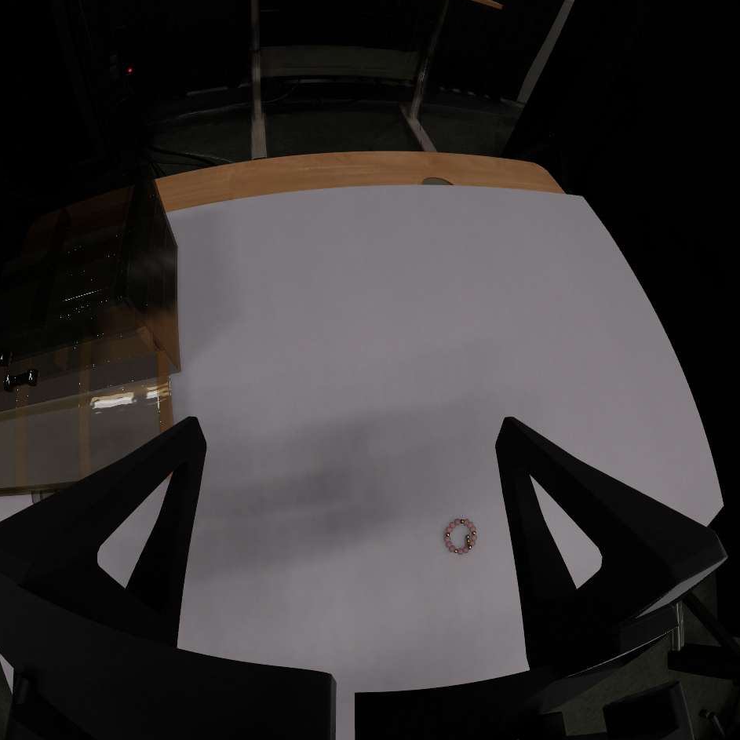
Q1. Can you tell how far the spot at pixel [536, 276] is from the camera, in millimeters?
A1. 353

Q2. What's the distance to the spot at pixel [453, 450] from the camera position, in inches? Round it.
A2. 10

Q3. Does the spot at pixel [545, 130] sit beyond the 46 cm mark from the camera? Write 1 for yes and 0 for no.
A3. 1

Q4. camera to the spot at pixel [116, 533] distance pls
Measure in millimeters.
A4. 194

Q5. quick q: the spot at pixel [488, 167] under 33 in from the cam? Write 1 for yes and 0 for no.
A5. 1

